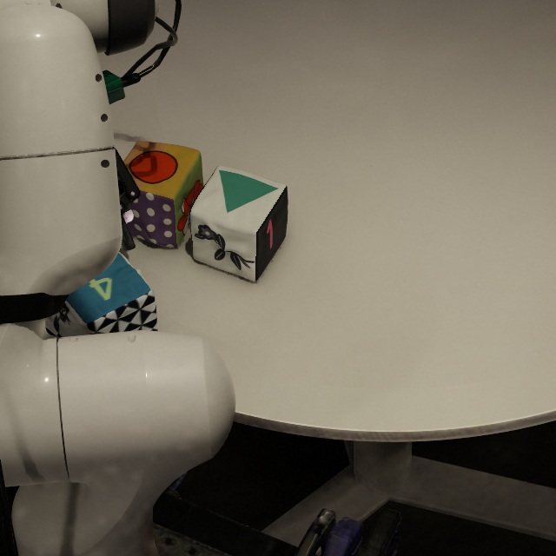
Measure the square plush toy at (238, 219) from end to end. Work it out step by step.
Real size ≈ 10.5 cm
Endpoints: (221, 269), (255, 174)
Size in pixels = √((255 − 221)² + (269 − 174)²) = 101 px
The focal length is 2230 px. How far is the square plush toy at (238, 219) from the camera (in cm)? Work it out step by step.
Depth = focal length × real size ÷ size in pixels = 2230 × 10.5 ÷ 101 = 231.8 cm
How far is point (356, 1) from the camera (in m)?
2.63
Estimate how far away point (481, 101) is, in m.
2.51
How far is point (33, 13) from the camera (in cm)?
162.8
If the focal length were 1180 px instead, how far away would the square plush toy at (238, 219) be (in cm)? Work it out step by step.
Depth = focal length × real size ÷ size in pixels = 1180 × 10.5 ÷ 101 = 122.7 cm
